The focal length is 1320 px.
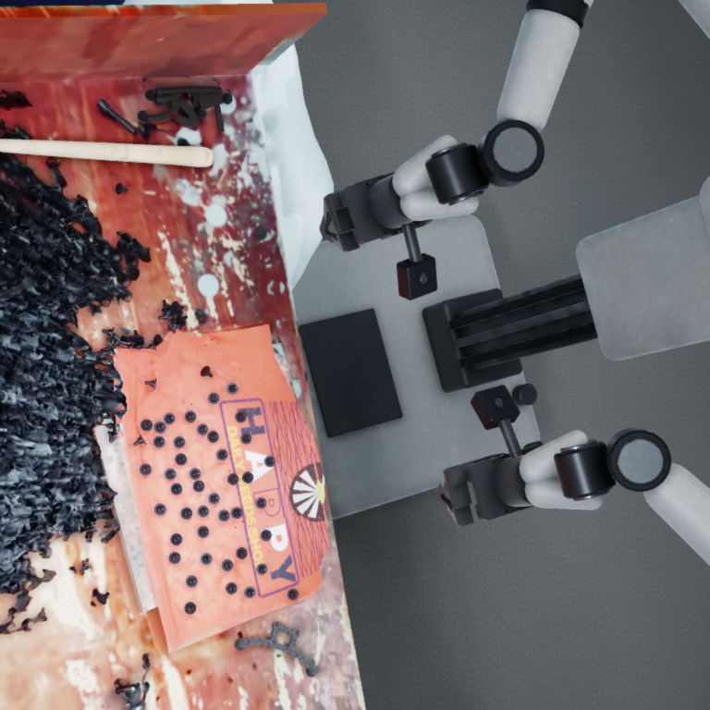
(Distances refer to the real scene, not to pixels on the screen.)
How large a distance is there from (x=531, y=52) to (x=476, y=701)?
1.51m

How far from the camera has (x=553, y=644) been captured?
2.61 meters

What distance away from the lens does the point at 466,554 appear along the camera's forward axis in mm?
2556

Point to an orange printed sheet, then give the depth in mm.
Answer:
(225, 359), 1582 mm

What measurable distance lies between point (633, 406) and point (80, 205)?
156.5 cm

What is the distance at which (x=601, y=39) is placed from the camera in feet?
9.47

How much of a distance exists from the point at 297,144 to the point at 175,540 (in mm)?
586

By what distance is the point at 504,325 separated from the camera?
7.068 ft

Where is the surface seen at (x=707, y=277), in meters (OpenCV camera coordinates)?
(0.413, -0.090, 1.550)

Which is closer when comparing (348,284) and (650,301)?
(650,301)

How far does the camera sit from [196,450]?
5.085ft

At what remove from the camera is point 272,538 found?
5.169ft

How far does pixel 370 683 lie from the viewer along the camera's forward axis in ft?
7.97

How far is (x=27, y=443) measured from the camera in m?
1.45

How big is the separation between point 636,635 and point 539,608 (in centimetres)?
24.1

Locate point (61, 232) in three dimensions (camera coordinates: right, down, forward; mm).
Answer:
(-338, -141, 1524)

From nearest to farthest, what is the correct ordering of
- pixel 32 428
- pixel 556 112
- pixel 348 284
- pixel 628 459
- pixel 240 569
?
pixel 628 459
pixel 32 428
pixel 240 569
pixel 348 284
pixel 556 112

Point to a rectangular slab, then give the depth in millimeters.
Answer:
[132, 542], 1505 millimeters

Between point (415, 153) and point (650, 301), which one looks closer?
point (650, 301)
